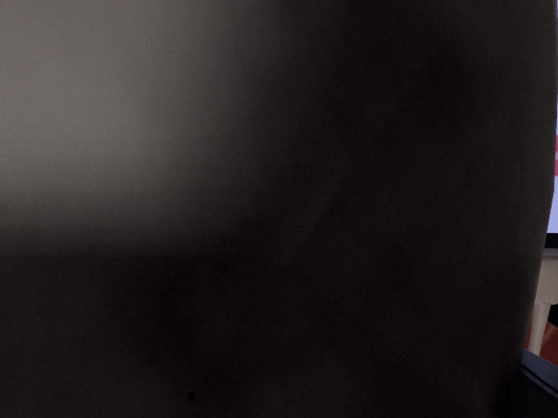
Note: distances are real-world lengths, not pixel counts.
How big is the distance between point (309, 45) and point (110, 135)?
0.03 metres

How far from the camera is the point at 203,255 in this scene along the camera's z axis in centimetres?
7.6

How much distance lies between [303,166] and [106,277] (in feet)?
0.10

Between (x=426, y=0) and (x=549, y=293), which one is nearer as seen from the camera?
(x=426, y=0)

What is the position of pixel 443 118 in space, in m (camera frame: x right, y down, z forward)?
(0.020, -0.011, 0.075)

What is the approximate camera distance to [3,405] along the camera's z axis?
0.08m

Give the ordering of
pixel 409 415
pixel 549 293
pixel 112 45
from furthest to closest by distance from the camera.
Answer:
1. pixel 549 293
2. pixel 409 415
3. pixel 112 45

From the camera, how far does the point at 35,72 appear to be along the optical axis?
66 mm

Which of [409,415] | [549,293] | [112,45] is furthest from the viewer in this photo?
[549,293]

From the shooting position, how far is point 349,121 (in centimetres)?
7.4

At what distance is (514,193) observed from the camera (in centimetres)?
7.9

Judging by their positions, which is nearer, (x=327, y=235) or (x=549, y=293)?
(x=327, y=235)

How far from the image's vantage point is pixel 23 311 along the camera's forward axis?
0.07m

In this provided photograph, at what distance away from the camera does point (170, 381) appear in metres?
0.08

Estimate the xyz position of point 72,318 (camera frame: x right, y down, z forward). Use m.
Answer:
(-0.027, 0.014, 0.075)

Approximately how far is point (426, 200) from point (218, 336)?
32 mm

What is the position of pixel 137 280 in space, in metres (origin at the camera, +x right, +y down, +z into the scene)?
(-0.018, 0.009, 0.075)

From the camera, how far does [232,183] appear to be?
74 millimetres

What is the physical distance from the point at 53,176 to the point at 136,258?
15 millimetres

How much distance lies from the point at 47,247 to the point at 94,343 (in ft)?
0.05

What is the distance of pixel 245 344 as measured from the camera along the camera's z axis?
0.08 m

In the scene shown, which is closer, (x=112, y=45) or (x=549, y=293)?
(x=112, y=45)
